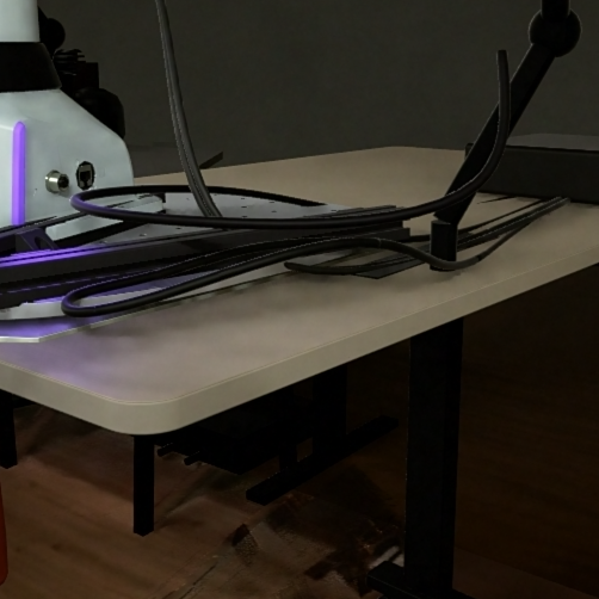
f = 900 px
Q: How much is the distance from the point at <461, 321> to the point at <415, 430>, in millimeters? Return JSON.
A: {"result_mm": 216}
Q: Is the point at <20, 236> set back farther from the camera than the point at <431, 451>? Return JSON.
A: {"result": false}
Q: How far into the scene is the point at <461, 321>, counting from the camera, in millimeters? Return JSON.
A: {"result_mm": 1563}
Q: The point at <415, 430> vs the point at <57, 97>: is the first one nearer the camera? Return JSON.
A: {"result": false}
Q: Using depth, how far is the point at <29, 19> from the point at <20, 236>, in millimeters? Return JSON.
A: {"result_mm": 169}
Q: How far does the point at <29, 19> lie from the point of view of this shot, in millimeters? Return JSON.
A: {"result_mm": 656}
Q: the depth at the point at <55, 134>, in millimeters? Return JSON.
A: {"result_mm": 676}
